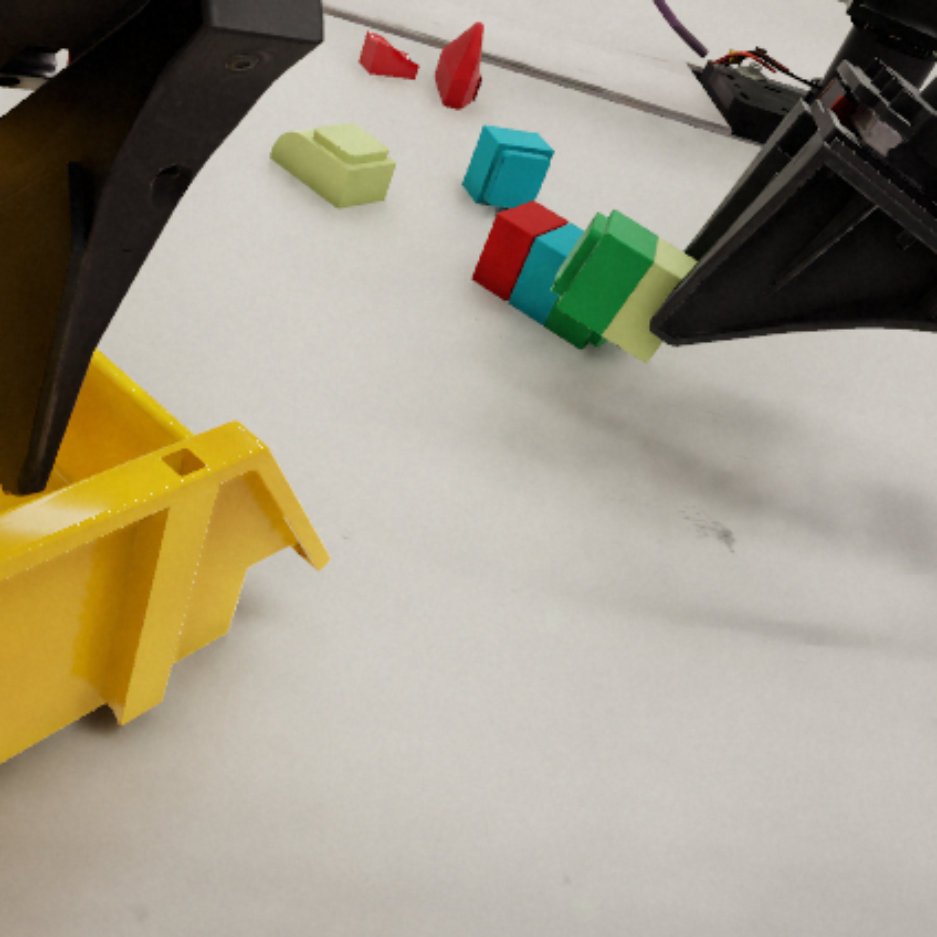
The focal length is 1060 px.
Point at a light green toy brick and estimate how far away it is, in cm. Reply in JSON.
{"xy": [359, 173], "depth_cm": 46.8}
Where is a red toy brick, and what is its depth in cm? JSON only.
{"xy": [454, 91], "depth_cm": 60.3}
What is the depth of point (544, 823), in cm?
26.0
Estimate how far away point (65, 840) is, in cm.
22.2
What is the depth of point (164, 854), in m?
0.226
